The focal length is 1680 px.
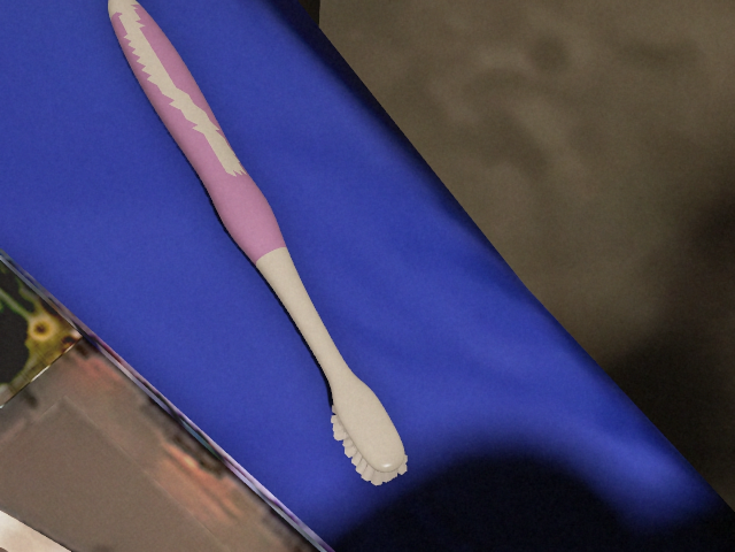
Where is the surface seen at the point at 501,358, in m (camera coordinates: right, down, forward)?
(0.040, 0.025, 0.508)

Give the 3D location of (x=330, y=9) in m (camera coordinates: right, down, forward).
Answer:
(-0.032, -0.226, 1.430)

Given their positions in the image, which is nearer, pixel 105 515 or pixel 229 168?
pixel 105 515

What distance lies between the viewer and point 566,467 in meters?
0.49

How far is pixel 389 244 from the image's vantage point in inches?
20.53

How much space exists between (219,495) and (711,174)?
0.98 meters

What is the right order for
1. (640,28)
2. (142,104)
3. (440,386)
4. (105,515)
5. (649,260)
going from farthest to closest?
1. (640,28)
2. (649,260)
3. (142,104)
4. (440,386)
5. (105,515)

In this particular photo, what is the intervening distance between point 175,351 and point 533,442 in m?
0.11

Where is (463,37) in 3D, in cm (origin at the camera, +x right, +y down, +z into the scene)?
(8.1, -20.3, 142.8)

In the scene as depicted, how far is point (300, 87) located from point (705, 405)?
2.716 feet

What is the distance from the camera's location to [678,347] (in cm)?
132.2

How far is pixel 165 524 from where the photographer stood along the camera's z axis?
1.540 ft

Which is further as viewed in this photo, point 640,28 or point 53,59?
point 640,28

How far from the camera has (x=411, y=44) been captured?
1.42 metres

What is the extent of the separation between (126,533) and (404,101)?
960 mm

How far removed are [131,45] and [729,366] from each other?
875 millimetres

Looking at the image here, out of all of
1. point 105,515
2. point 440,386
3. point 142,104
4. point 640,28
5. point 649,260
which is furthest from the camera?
point 640,28

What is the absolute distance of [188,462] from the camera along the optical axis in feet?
1.57

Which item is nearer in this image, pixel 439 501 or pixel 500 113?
pixel 439 501

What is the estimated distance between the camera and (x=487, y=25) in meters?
1.44

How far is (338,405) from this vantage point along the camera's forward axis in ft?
1.60

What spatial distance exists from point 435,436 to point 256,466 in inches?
2.11

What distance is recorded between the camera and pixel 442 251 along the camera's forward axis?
52.2 cm
